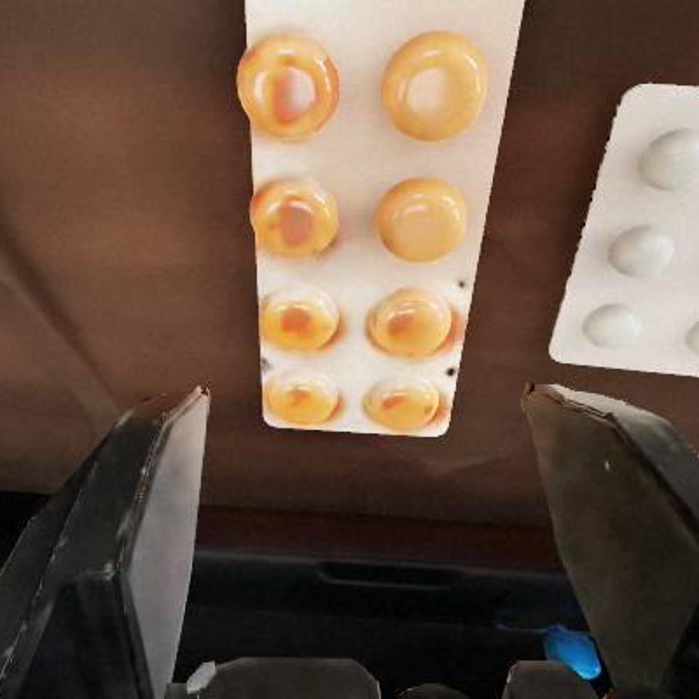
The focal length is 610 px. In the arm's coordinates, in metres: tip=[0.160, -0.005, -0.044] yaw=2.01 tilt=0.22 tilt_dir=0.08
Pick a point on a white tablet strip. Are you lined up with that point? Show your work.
White tablet strip: pixel (698, 208)
Spot straight below the gripper: (366, 302)
Error right in the image ≈ 0.058 m
Error up in the image ≈ 0.025 m
Image right, in the arm's axes = (cos(yaw), sin(yaw)) = (cos(2.01), sin(2.01)) = (-0.425, 0.905)
Image up, in the arm's axes = (-sin(yaw), cos(yaw)) = (-0.905, -0.425)
Move = error right · image right + error up · image up = 0.058 · (-0.425, 0.905) + 0.025 · (-0.905, -0.425) = (-0.047, 0.042) m
Target = tip + move = (0.160, -0.005) + (-0.047, 0.042) = (0.113, 0.037) m
Distance to move = √((-0.047)² + 0.042²) = 0.063 m
Lined up (within 0.02 m)? 0.063 ≥ 0.02, so no
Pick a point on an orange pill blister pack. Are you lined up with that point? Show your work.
Orange pill blister pack: pixel (327, 165)
Spot straight below the gripper: (366, 302)
Error right in the image ≈ -0.010 m
Error up in the image ≈ 0.030 m
Image right, in the arm's axes = (cos(yaw), sin(yaw)) = (cos(2.01), sin(2.01)) = (-0.425, 0.905)
Image up, in the arm's axes = (-sin(yaw), cos(yaw)) = (-0.905, -0.425)
Move = error right · image right + error up · image up = -0.010 · (-0.425, 0.905) + 0.030 · (-0.905, -0.425) = (-0.023, -0.022) m
Target = tip + move = (0.160, -0.005) + (-0.023, -0.022) = (0.137, -0.027) m
Distance to move = √((-0.023)² + (-0.022)²) = 0.032 m
Lined up (within 0.02 m)? 0.032 ≥ 0.02, so no
